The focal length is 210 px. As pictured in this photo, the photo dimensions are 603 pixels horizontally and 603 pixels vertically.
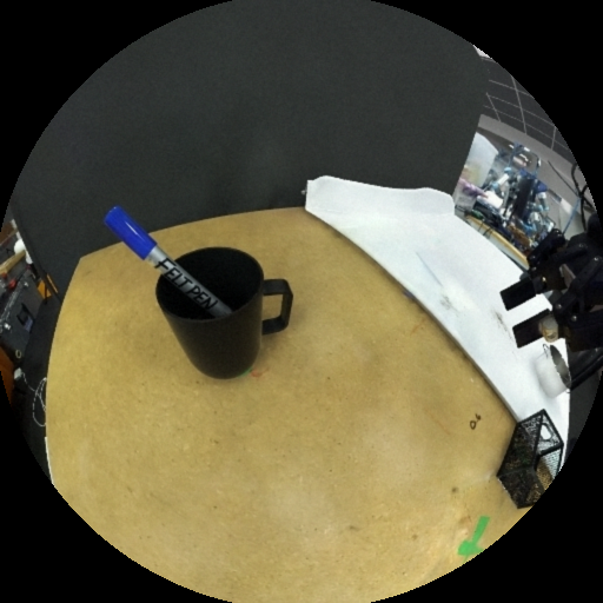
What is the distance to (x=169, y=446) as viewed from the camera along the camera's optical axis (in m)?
0.136

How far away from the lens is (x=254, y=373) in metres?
0.208

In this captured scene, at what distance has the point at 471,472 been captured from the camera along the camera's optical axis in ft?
0.444

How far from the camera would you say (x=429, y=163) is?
0.668 meters

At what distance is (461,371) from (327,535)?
27.1 centimetres

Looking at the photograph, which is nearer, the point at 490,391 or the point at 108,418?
the point at 108,418

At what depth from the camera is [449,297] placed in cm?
35.3

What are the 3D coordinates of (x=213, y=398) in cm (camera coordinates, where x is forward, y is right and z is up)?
(18.1, -8.6, -9.5)

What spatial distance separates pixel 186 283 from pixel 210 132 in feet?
1.253

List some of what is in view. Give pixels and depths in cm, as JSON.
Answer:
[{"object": "blue capped marker pen", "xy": [169, 272], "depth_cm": 13.3}]

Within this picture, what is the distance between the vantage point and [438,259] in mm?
459

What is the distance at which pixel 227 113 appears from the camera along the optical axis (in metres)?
0.294

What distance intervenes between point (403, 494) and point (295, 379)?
0.171m

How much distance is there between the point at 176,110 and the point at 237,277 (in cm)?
38.7

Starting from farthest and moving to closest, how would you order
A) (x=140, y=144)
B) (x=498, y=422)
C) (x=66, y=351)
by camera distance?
(x=140, y=144), (x=498, y=422), (x=66, y=351)

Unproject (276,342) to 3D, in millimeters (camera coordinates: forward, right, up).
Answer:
(239, -29, -46)

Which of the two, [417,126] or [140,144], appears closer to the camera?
[140,144]

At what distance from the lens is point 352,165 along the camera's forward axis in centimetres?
53.8
